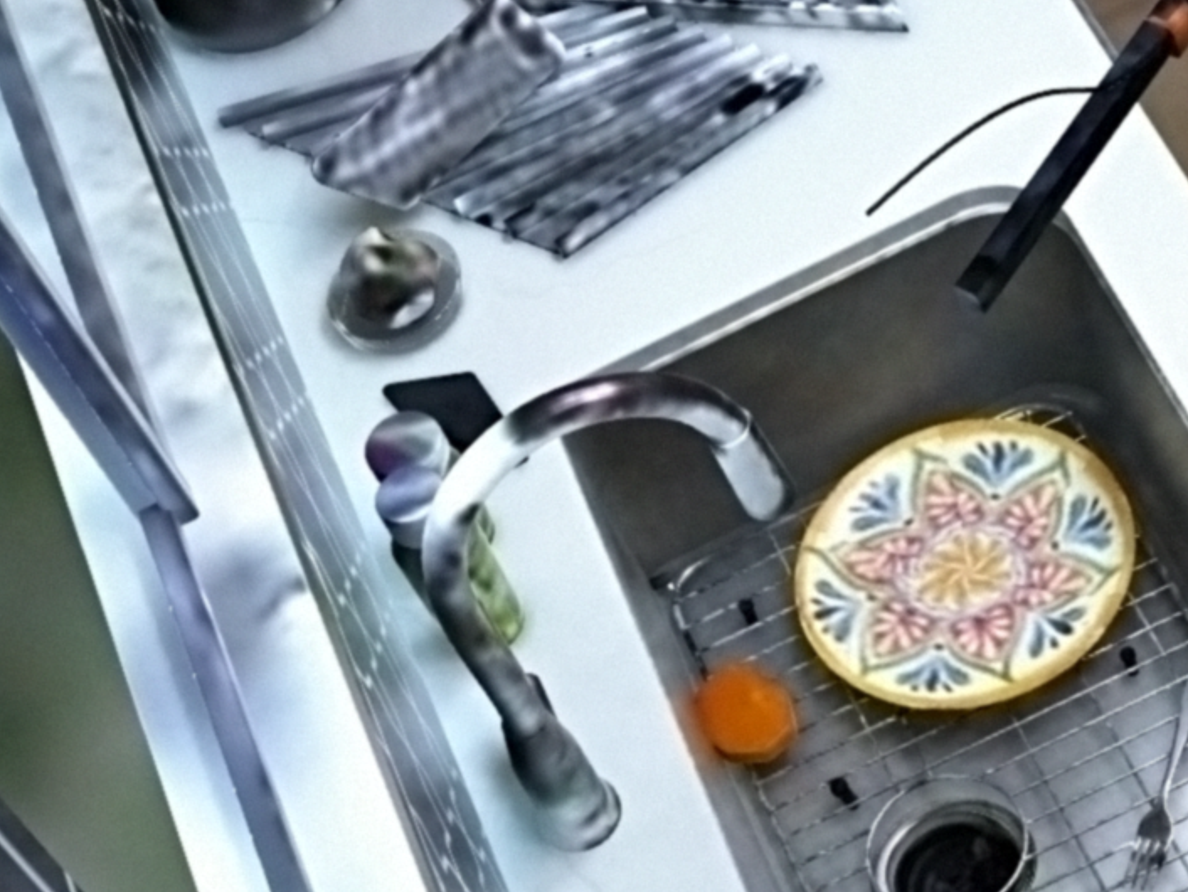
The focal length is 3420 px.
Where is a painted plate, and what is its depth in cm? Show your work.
Pixel: (978, 583)
Endpoints: (795, 564), (1134, 564)
Size in pixels = 1134 − 795 = 339 px
Real size ≈ 26.3 cm
Distance = focal length × real size ÷ size in pixels = 3420 × 26.3 ÷ 339 = 265.3 cm
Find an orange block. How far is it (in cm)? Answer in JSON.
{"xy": [756, 719], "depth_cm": 256.3}
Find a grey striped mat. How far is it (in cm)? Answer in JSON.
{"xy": [532, 91], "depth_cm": 264.0}
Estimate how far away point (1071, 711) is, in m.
2.557
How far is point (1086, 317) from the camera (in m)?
2.587
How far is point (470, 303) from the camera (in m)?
2.579
